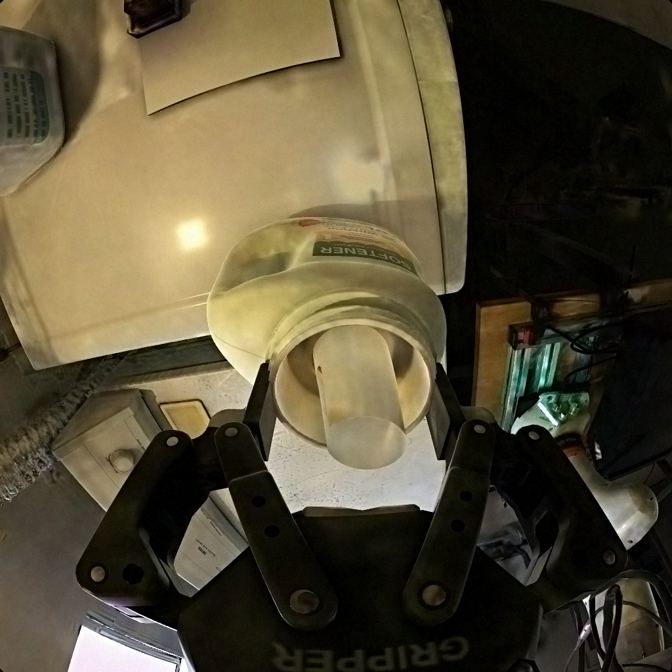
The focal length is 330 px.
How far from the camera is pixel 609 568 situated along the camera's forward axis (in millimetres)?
45

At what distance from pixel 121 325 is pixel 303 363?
12.72 inches

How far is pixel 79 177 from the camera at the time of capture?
0.265m

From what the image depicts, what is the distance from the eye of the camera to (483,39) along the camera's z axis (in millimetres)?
852

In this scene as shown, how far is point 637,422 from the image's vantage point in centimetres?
51.8

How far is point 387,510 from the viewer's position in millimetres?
74

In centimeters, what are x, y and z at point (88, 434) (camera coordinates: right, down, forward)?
(-40.0, 15.8, 40.4)

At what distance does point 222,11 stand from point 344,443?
382 millimetres

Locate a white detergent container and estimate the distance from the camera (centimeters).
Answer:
(341, 288), 12.4 centimeters

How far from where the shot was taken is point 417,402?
5.37 inches

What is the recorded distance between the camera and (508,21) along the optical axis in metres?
0.784

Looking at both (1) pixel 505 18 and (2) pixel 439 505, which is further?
(1) pixel 505 18

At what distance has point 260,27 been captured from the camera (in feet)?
0.666

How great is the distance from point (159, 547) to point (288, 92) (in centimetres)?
33.7

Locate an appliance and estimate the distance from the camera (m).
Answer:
(453, 157), 0.269 m

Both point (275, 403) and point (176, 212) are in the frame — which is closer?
point (275, 403)

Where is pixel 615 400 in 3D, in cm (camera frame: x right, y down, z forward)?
(68.8, 15.9, 58.5)

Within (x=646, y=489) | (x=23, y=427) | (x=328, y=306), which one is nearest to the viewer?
(x=328, y=306)

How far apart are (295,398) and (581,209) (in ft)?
5.150
